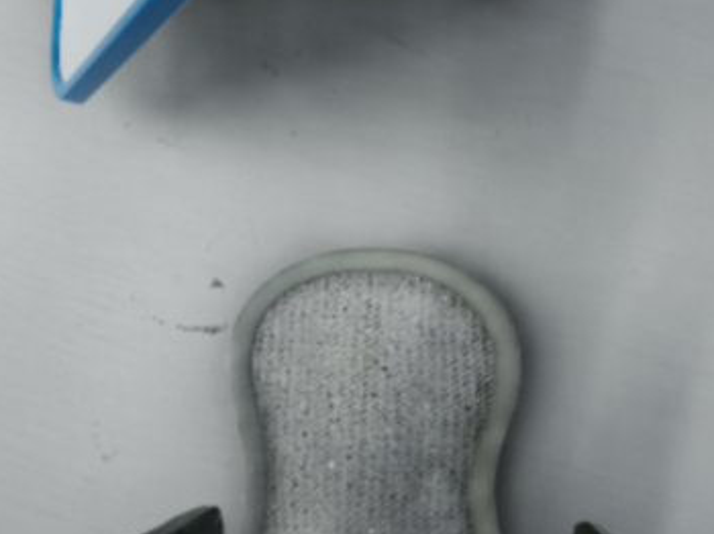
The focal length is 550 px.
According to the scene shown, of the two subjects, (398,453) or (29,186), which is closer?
(398,453)

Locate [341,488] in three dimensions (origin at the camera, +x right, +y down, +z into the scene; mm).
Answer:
(-4, 70, 168)

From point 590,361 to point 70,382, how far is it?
18.3cm

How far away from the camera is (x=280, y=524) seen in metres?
0.169

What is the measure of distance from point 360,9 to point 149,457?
0.175 meters

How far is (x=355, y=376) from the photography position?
171 mm

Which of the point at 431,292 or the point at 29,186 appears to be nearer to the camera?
the point at 431,292

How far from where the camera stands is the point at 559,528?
0.583 ft

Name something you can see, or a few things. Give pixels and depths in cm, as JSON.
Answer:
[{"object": "grey dish sponge", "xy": [394, 402], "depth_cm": 16.9}]

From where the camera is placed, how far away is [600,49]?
19.3 centimetres

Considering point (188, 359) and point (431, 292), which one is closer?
point (431, 292)

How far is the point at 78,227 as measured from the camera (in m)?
0.204

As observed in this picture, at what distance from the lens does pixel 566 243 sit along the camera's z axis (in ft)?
0.614

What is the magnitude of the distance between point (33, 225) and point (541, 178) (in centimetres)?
18.0

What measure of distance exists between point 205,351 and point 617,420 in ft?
0.478

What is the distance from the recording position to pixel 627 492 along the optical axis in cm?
17.7

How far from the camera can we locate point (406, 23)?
20.0 cm

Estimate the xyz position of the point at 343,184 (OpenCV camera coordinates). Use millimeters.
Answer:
(-4, -28, 196)
